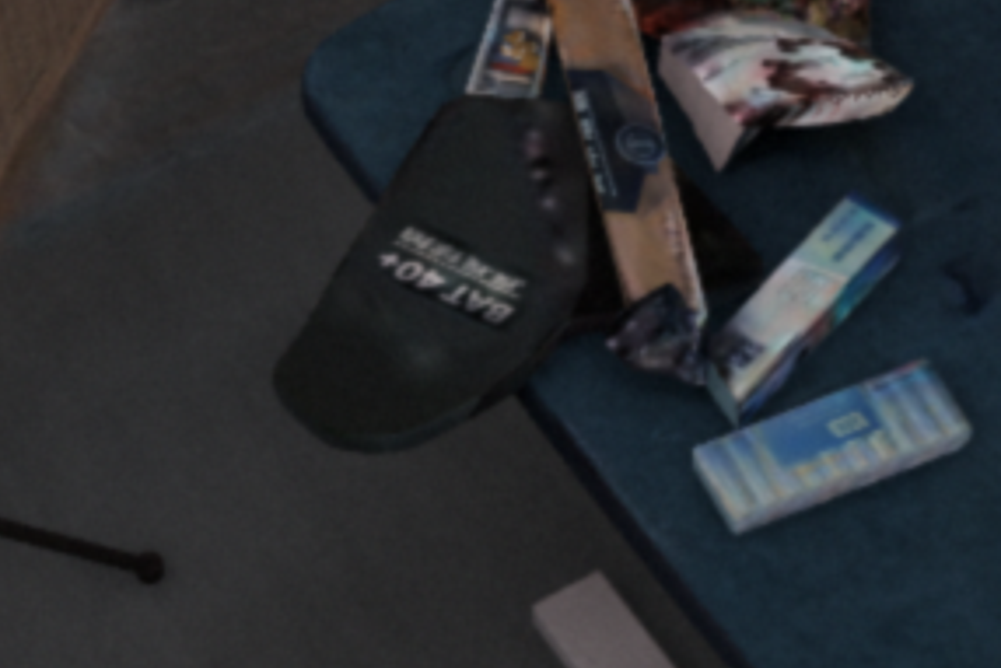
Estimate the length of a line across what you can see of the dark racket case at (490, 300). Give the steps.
Real size ≈ 14.0 cm
Opposite edges: (366, 224), (563, 345)
Size in pixels = √((563 − 366)² + (345 − 224)²) = 231 px
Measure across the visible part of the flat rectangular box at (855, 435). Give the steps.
Real size ≈ 14.9 cm
Opposite edges: (710, 493), (952, 398)
Size in pixels = √((952 − 710)² + (493 − 398)²) = 260 px
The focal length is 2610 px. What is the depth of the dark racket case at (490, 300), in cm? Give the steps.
Distance from the camera = focal length × real size ÷ size in pixels = 2610 × 14.0 ÷ 231 = 158.2 cm
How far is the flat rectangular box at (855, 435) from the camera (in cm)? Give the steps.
Distance from the camera = focal length × real size ÷ size in pixels = 2610 × 14.9 ÷ 260 = 149.6 cm
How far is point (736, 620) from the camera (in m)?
1.402
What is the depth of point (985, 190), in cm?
154.6
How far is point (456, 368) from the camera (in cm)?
148.2
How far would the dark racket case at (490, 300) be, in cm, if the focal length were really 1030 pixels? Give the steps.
Distance from the camera = focal length × real size ÷ size in pixels = 1030 × 14.0 ÷ 231 = 62.4 cm
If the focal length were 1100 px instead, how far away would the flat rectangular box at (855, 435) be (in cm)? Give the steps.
Distance from the camera = focal length × real size ÷ size in pixels = 1100 × 14.9 ÷ 260 = 63.0 cm
